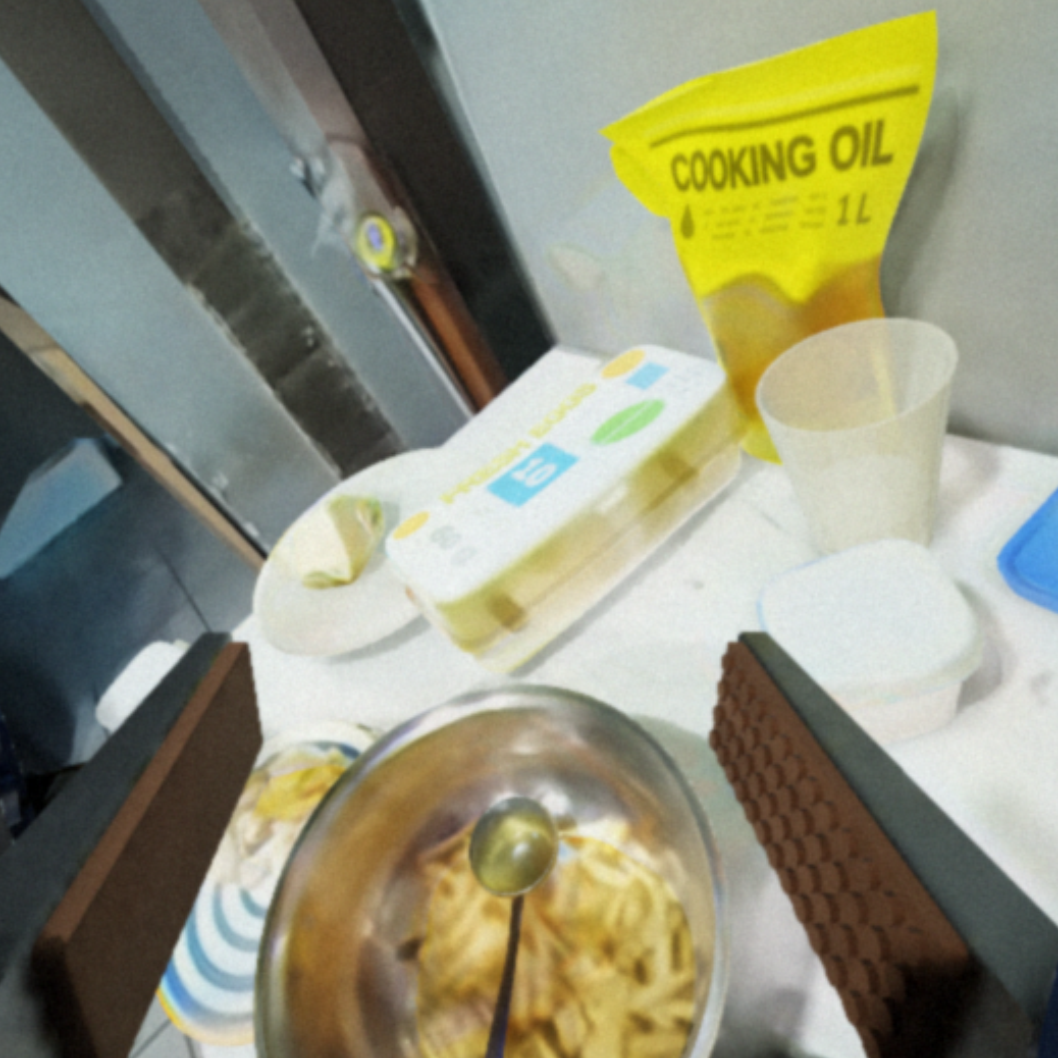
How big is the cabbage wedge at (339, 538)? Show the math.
Actual size ~ 8.4 cm
Endpoints: (337, 493), (342, 584)
Apparent size = sqrt((342 - 337)**2 + (584 - 493)**2) = 91 px
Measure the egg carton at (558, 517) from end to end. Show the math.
Actual size ~ 24.8 cm
Endpoints: (427, 619), (731, 385)
Apparent size = sqrt((731 - 427)**2 + (619 - 385)**2) = 384 px
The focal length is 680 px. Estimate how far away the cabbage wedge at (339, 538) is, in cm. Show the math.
Depth = focal length * actual size / apparent size = 680 * 8.4 / 91 = 62.8 cm
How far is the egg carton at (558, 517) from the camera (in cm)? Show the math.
Depth = focal length * actual size / apparent size = 680 * 24.8 / 384 = 43.9 cm
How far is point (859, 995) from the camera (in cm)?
7.0
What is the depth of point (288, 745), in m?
0.51
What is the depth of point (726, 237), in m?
0.37
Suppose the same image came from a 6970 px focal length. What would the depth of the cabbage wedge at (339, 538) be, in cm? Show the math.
Depth = focal length * actual size / apparent size = 6970 * 8.4 / 91 = 643.4 cm
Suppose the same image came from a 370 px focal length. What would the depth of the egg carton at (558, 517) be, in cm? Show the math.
Depth = focal length * actual size / apparent size = 370 * 24.8 / 384 = 23.9 cm
